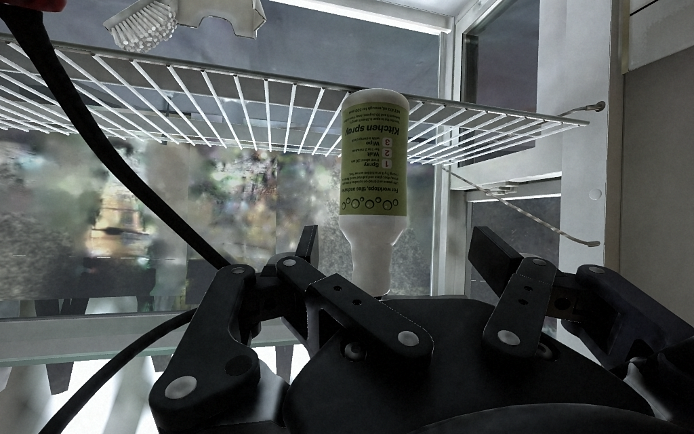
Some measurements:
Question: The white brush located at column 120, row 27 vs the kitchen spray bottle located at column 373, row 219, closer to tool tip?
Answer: The kitchen spray bottle

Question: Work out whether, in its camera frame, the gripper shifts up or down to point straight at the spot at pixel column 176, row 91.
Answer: Up

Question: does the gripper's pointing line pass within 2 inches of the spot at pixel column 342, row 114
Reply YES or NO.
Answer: NO

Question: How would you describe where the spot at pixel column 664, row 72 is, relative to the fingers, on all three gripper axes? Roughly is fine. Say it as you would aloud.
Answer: Right by twelve inches, up by four inches and forward by six inches

